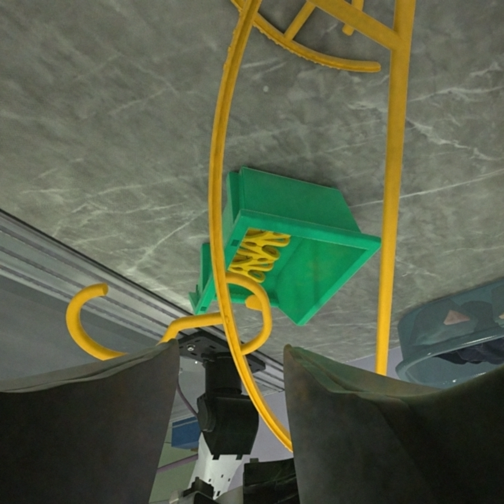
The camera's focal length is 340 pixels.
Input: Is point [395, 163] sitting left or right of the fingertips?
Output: Right.
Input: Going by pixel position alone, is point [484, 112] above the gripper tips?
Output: Yes.
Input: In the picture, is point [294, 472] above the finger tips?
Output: No.
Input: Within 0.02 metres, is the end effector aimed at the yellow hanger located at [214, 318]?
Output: No.
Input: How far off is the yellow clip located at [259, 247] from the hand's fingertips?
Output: 0.256 metres.
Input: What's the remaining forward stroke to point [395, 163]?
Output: 0.071 metres.
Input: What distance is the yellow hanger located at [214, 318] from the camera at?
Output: 0.189 metres.
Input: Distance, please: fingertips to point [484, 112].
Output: 0.298 metres.
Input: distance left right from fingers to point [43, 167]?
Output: Left 0.166 metres.
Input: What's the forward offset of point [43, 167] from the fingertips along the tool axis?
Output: 0.197 metres.
